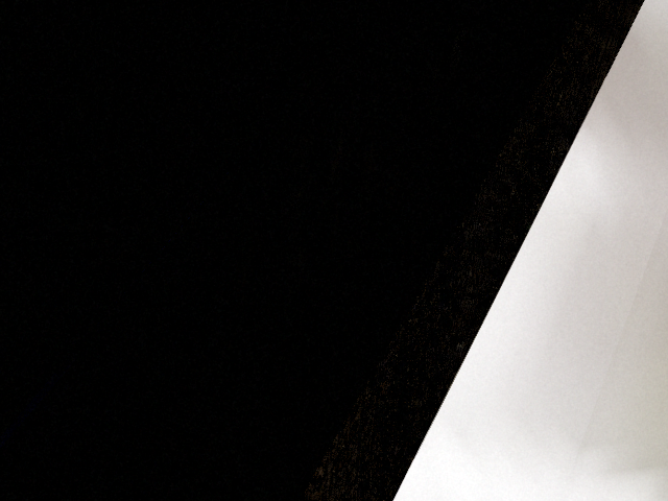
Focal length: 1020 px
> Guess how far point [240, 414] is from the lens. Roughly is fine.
5 ft
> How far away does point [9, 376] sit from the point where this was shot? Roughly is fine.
4 ft
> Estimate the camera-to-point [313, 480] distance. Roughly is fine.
6 ft
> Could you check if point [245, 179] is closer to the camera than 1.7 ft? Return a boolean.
False
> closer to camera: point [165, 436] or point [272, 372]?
Point [165, 436]
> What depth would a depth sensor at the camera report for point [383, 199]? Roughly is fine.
6 ft
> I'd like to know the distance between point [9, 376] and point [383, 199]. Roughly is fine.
2 ft
